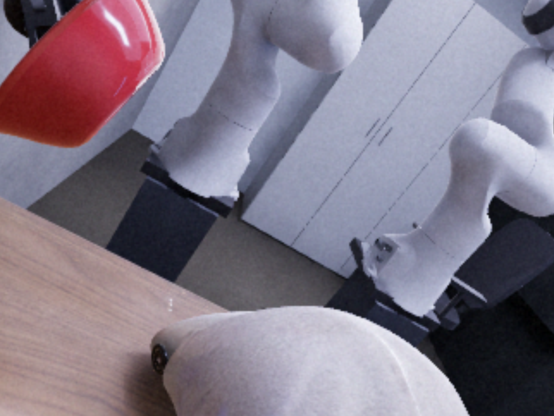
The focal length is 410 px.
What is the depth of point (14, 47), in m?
0.96
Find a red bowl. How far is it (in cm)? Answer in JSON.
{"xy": [43, 109], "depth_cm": 26.1}
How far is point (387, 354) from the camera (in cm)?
31.9
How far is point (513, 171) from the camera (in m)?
0.73
